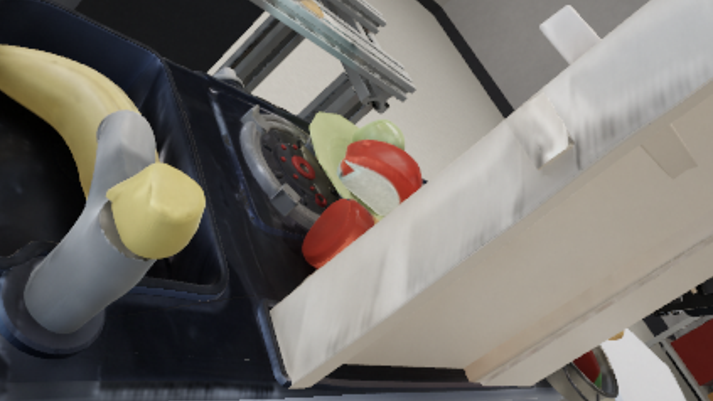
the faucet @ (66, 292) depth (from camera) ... 16.3 cm
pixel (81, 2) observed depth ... 51.4 cm
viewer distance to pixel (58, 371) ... 17.0 cm
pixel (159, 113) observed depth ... 29.1 cm
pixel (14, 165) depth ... 23.1 cm
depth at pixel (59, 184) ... 24.2 cm
